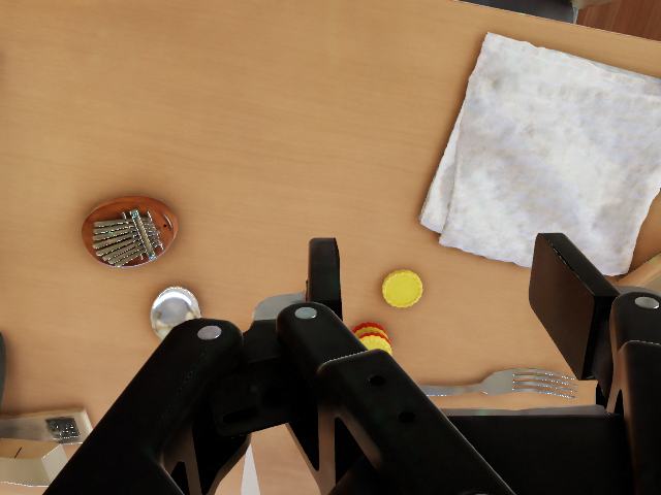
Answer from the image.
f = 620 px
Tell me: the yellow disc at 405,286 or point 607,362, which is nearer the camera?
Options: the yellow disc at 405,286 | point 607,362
point 607,362
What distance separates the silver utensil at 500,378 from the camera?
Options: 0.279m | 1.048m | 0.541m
0.541m
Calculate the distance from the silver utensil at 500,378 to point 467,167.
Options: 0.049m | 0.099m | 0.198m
0.198m
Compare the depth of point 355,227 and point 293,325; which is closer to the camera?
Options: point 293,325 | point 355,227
point 293,325
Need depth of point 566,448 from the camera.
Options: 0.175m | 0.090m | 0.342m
0.090m
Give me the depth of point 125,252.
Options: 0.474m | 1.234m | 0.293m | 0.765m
0.474m
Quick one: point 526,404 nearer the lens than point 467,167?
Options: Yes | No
No
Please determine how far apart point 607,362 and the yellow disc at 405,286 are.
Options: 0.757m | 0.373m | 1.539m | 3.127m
0.373m
